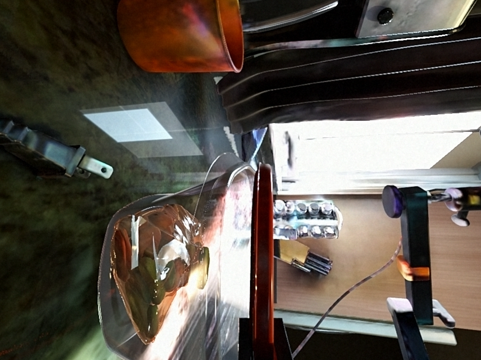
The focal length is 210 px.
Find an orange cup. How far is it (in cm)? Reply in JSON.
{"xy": [184, 28], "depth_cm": 14.6}
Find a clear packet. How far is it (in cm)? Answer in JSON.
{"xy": [125, 291], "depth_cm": 12.7}
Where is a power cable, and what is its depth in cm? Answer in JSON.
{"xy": [41, 154], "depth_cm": 9.3}
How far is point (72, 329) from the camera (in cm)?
12.1
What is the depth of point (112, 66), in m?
0.155
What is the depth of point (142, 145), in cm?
18.4
